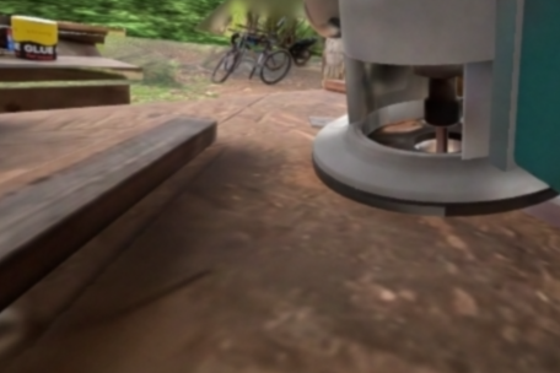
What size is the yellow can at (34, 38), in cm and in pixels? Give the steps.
Actual size ~ 9.8 cm
Edge pixels: (34, 17), (34, 60)
Size in pixels = 60 - 17 = 43 px
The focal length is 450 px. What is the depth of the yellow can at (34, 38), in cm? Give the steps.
Distance = focal length * actual size / size in pixels = 450 * 9.8 / 43 = 102.6 cm
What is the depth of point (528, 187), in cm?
19.8
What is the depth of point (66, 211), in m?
0.138
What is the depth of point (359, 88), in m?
0.272
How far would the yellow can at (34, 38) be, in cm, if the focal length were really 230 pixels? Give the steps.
Distance = focal length * actual size / size in pixels = 230 * 9.8 / 43 = 52.4 cm
